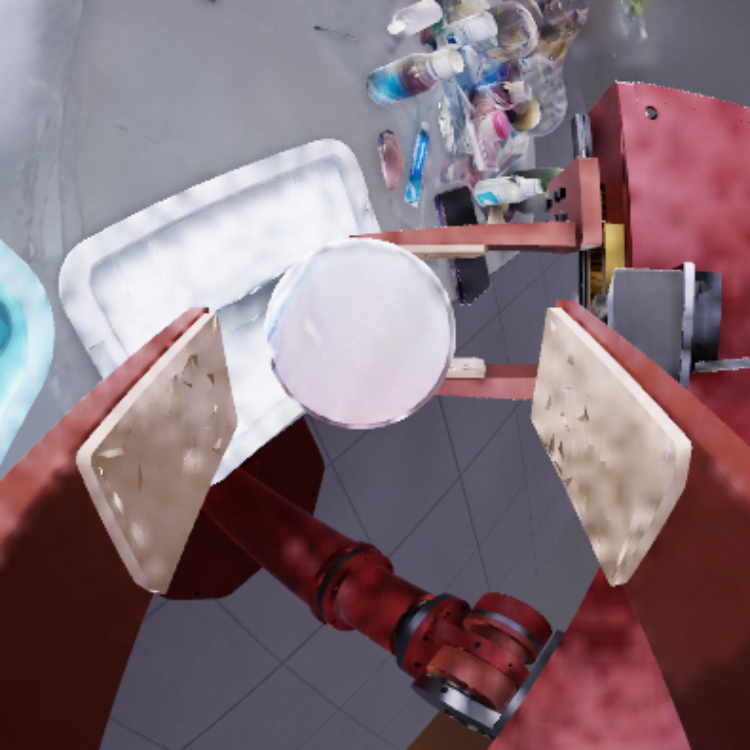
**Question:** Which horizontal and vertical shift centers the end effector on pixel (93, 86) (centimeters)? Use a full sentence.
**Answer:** The move is 22.8 cm to the left and 12.1 cm up.

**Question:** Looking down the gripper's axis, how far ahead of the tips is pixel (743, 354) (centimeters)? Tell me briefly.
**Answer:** Estimated 2.7 cm.

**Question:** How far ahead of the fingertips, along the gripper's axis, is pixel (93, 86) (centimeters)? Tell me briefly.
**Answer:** Around 24.3 cm to go.

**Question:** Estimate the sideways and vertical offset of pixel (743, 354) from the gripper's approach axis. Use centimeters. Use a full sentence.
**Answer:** Move the gripper 11.1 cm to the right and 1.2 cm down.

